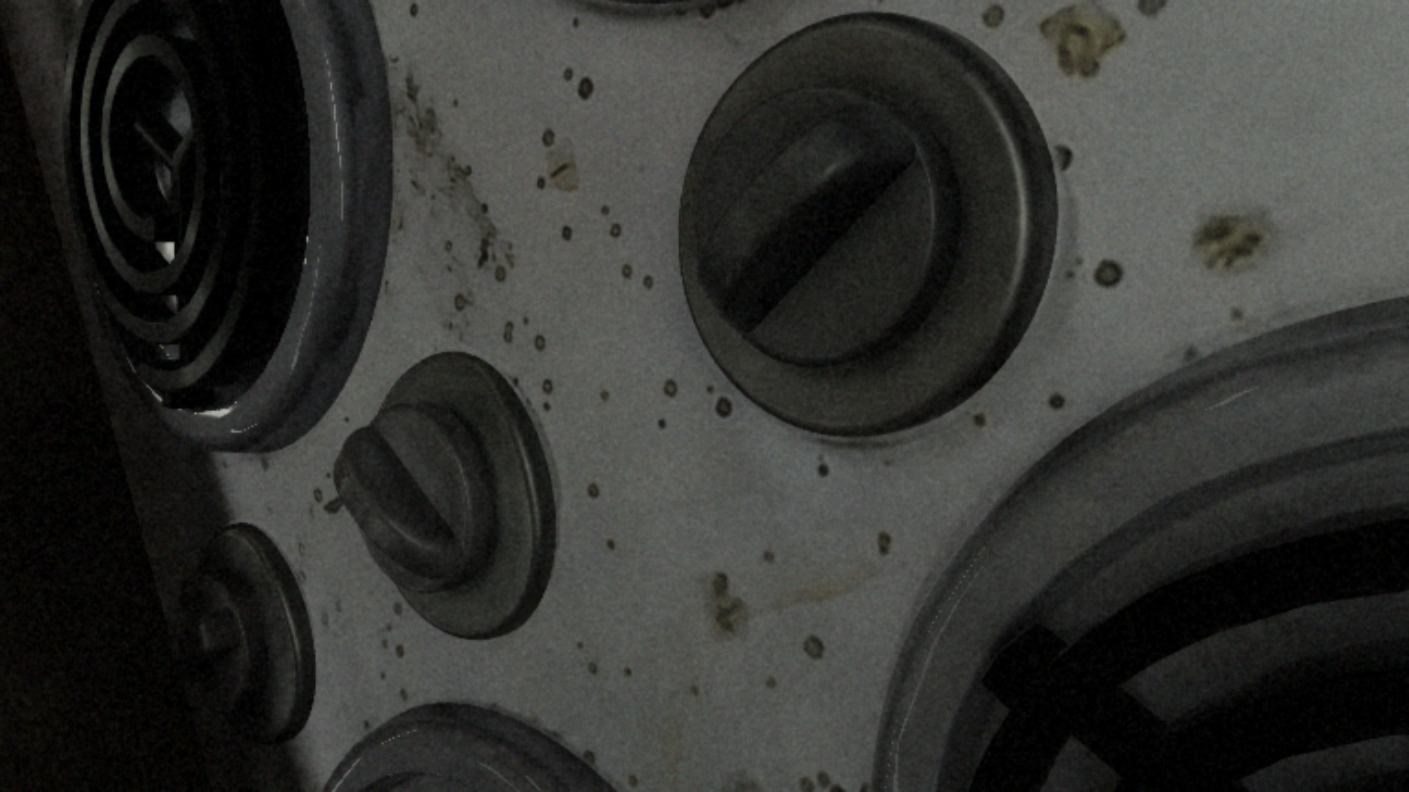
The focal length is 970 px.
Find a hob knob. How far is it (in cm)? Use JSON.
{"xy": [824, 272], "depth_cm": 11.7}
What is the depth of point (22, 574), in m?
0.256
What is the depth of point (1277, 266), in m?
0.097
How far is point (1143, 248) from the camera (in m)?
0.105
